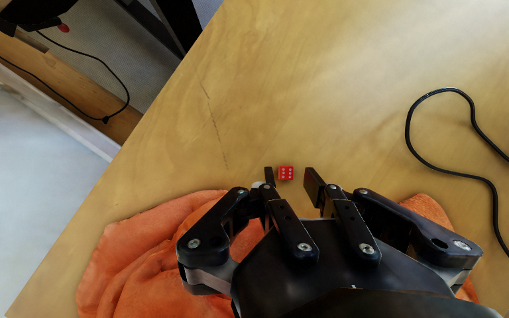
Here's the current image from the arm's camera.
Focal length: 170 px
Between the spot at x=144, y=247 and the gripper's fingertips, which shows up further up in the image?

the gripper's fingertips

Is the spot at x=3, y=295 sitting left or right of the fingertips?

left

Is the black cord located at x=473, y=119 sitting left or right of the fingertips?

right

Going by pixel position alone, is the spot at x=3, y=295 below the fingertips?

yes

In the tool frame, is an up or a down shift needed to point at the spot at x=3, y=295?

down

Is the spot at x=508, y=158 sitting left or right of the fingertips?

right

